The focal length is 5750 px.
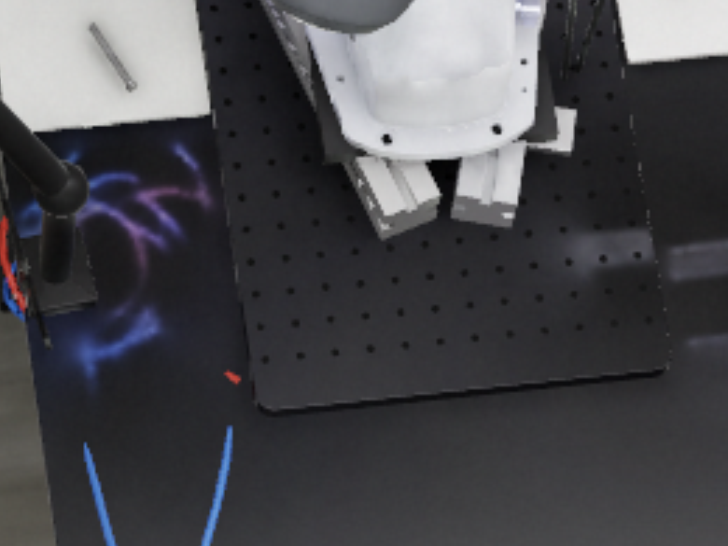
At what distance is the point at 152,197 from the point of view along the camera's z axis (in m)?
4.177

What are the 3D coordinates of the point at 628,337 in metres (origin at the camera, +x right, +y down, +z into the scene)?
(0.190, 0.046, 4.147)

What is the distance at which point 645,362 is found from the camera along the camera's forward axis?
4.141m

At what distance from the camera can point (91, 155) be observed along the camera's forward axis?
13.732 feet

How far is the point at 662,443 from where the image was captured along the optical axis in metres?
4.134

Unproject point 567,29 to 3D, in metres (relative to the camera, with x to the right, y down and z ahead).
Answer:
(0.146, -0.175, 4.133)

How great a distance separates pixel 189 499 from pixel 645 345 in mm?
349

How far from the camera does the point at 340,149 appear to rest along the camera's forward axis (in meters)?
4.129

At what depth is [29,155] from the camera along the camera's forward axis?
393.5 cm

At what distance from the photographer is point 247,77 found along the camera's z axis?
13.790ft

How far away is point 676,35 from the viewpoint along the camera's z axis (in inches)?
167.41

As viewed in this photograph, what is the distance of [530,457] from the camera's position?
4122mm

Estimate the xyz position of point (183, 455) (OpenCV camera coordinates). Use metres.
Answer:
(-0.129, 0.130, 4.102)
